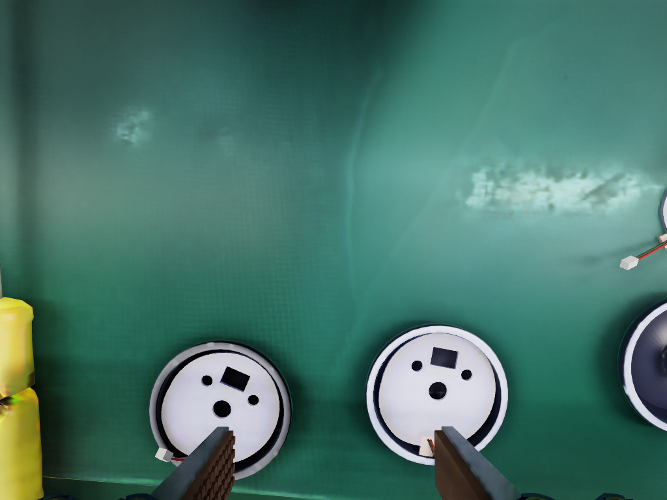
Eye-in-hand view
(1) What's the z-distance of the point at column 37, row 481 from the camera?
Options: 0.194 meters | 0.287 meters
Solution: 0.194 meters
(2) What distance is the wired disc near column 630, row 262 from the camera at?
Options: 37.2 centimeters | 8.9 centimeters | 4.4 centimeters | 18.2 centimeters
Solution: 18.2 centimeters
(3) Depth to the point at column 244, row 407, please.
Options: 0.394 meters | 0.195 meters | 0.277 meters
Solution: 0.195 meters
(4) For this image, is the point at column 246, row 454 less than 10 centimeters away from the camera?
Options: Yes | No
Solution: No
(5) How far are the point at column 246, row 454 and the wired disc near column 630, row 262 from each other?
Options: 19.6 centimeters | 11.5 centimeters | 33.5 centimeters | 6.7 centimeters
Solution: 19.6 centimeters
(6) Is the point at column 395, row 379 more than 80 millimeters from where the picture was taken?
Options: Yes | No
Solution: Yes
